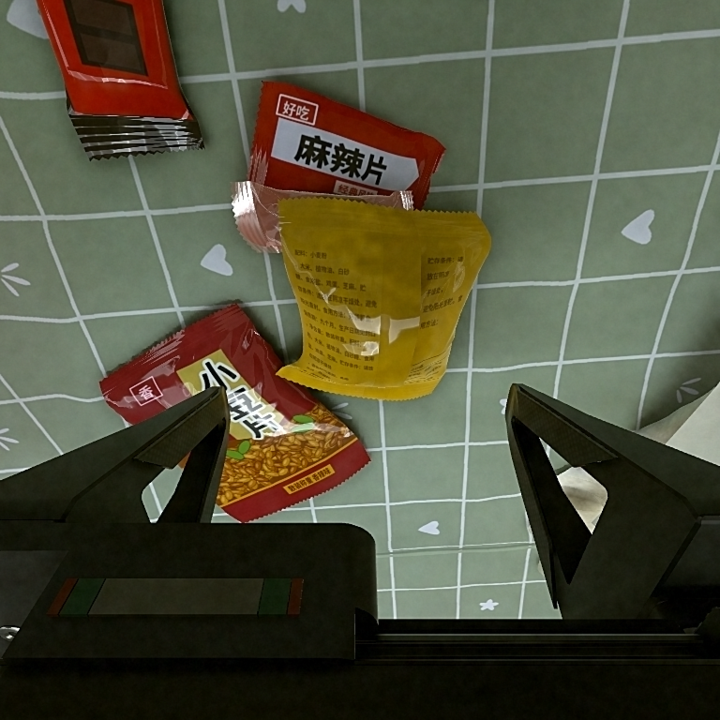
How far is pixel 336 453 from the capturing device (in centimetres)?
25.5

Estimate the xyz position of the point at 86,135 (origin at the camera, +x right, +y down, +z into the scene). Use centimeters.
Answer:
(-10.8, -8.9, 17.3)

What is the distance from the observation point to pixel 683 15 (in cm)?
16.3

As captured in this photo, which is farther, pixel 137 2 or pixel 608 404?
pixel 608 404

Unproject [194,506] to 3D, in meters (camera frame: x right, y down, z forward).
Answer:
(-0.048, 0.042, 0.127)

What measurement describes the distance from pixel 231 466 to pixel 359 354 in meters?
0.120

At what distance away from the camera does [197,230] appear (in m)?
0.201

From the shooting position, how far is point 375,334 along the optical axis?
0.181 metres

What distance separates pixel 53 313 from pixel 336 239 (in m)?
0.155

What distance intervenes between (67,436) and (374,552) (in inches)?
10.14

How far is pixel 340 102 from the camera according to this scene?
177mm

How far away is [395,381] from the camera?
0.197 metres

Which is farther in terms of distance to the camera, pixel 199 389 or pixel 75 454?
pixel 199 389

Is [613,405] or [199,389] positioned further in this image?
[613,405]

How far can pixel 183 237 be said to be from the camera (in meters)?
0.202

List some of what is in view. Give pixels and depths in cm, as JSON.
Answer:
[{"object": "yellow snack packet", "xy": [387, 329], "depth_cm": 17.9}, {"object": "chocolate bar", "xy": [97, 75], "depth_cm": 15.7}]

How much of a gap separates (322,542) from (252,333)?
0.547ft

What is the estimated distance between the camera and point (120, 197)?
0.632 ft
